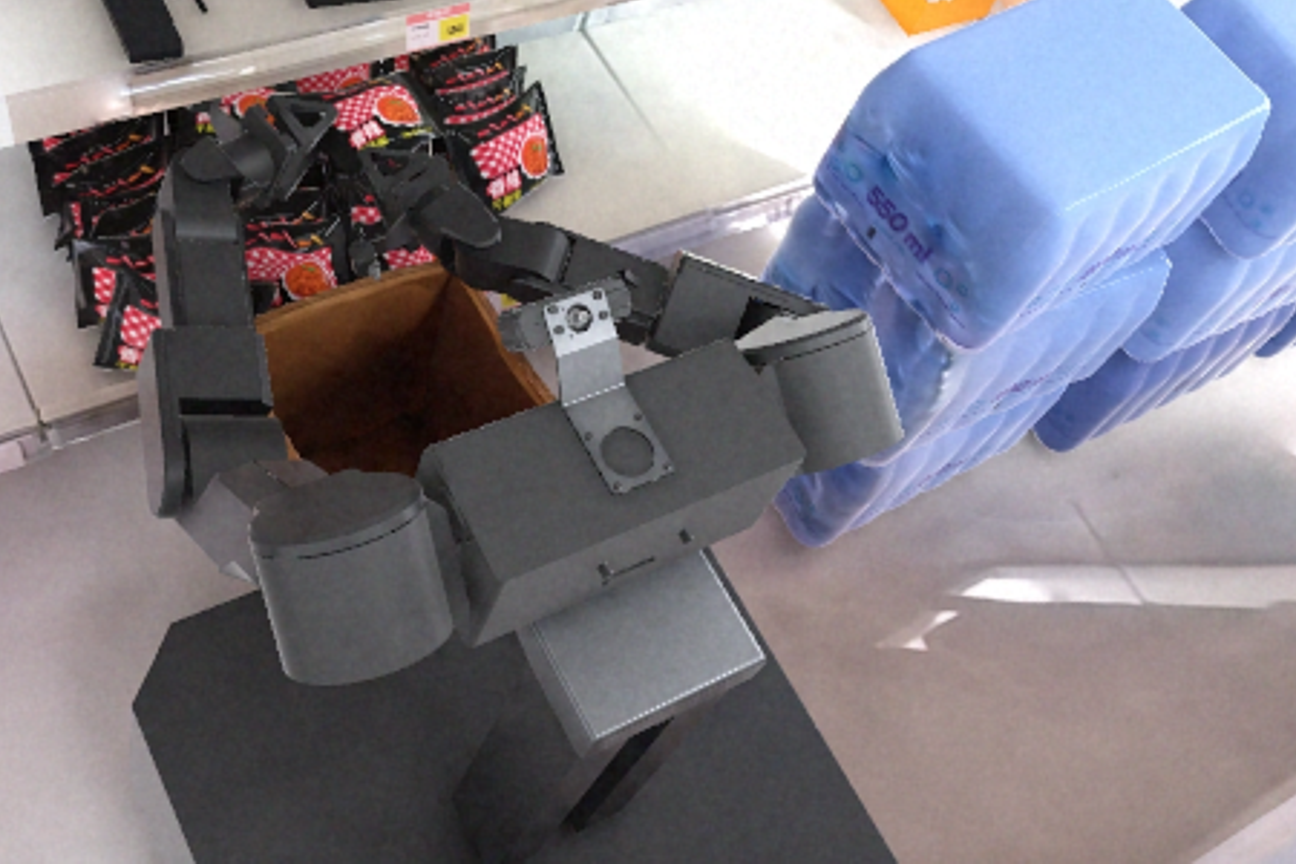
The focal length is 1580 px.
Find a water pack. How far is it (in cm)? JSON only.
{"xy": [972, 191], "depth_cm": 152.9}
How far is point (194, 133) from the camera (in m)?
1.832
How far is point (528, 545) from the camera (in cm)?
105.7
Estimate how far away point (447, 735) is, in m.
1.504
